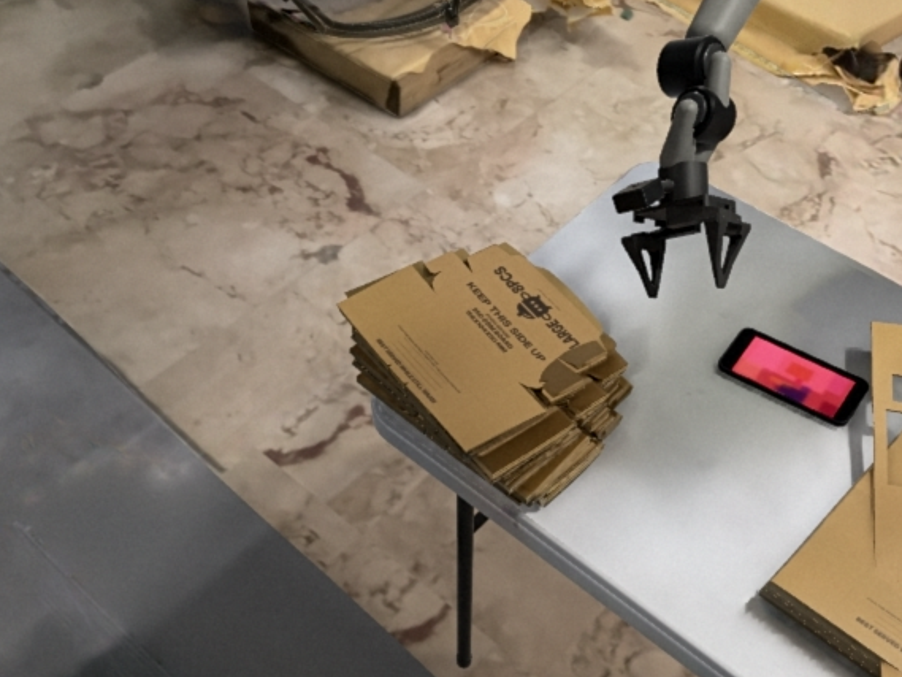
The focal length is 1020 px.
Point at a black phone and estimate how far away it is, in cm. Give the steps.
Position in the image: (840, 400)
Endpoints: (729, 345), (858, 407)
Size in the image = √((858 - 729)² + (407 - 345)²) = 143 px
Actual size ≈ 16.8 cm
Depth = focal length · actual size / size in the image = 1020 · 16.8 / 143 = 119.8 cm
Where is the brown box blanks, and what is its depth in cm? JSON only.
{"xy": [458, 330], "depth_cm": 115.4}
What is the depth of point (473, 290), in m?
1.188
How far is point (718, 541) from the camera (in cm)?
112.7
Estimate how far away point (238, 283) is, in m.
2.445
